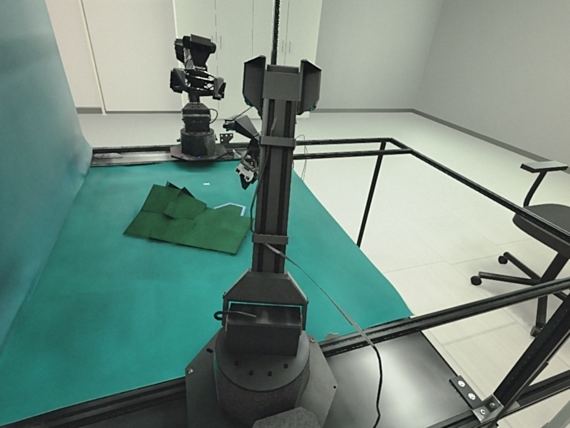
more distant: the spot at pixel column 157, row 397 or the folded green shirt located at column 166, row 220:
the folded green shirt located at column 166, row 220
range to the spot at pixel column 6, row 385:
45 cm
the spot at pixel column 418, row 362 z-depth:
54 cm
